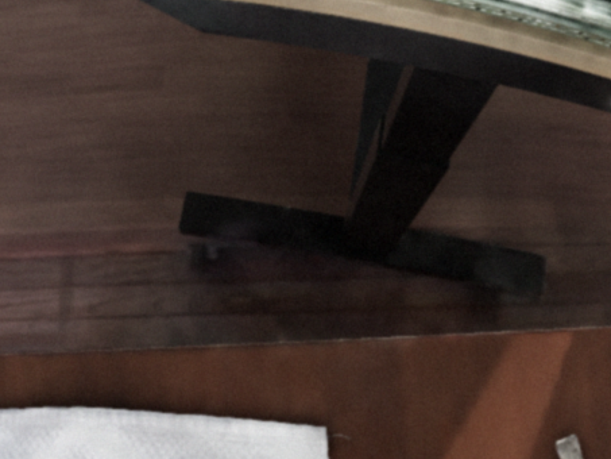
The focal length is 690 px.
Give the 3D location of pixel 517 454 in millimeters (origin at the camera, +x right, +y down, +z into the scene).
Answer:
(132, 135, 394)

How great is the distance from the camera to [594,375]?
41.2 cm

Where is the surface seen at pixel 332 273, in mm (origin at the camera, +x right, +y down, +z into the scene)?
(48, 77, 1210)

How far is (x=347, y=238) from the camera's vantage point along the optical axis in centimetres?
106.5

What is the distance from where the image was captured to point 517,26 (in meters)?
0.475

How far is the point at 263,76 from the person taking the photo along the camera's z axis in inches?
52.22

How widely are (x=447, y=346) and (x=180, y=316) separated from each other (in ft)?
2.681

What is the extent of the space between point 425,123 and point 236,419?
39.2cm

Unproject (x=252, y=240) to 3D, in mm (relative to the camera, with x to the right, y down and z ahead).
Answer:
(-84, 18, 1097)

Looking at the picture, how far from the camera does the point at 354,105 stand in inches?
51.91

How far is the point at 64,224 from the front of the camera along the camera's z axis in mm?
1205

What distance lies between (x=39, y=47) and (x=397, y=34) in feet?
3.439

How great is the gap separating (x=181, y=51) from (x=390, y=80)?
42.8 centimetres

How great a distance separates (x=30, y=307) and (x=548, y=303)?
3.102 feet

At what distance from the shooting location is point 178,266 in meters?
1.195

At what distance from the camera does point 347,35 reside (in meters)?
0.517

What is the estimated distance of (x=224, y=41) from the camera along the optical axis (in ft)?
4.420
